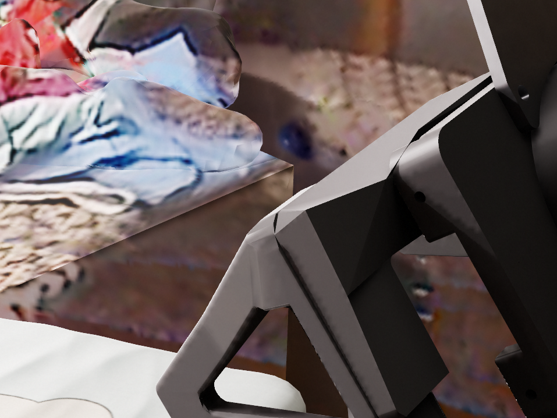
(1) I want to know how far the spot at pixel (383, 393) is from the camera.
Solution: 0.341 metres
(2) Tell me if the spot at pixel (407, 200) is farther away than the spot at pixel (206, 7).
Solution: no
(3) Depth of the spot at pixel (348, 205) from the viewer?
Solution: 0.340 metres
(4) How far does the spot at pixel (244, 241) lie from the point of view of this shot?
Solution: 0.347 metres
(5) Compute the depth of the spot at pixel (493, 36) in camera coordinates.
Solution: 0.359 metres
(6) how far is it the spot at pixel (206, 7) to the spot at pixel (348, 205)
Solution: 1.390 metres
(7) distance camera the spot at pixel (415, 126)
Solution: 0.373 metres
